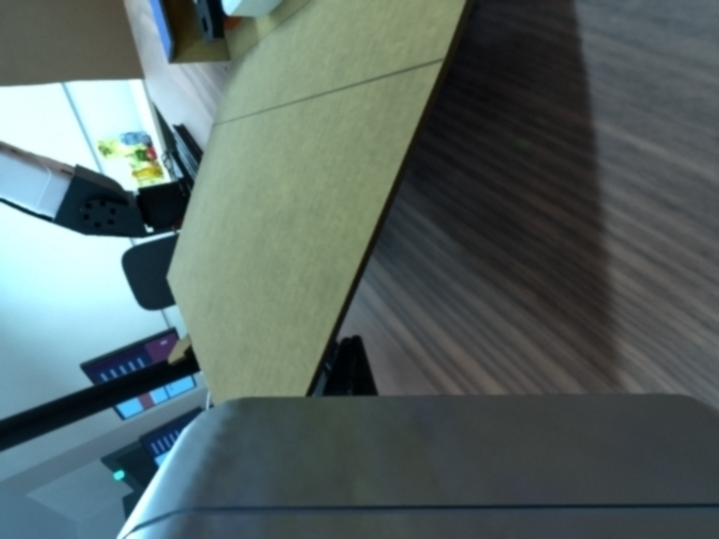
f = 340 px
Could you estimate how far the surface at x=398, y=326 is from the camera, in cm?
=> 20.1 centimeters
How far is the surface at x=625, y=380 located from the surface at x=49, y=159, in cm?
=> 55.2 centimeters
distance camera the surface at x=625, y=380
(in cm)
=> 10.1 centimeters
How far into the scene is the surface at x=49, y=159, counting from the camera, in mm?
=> 397 millimeters
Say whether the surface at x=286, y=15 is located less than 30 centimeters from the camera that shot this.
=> yes
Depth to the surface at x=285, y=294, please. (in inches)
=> 4.6 inches
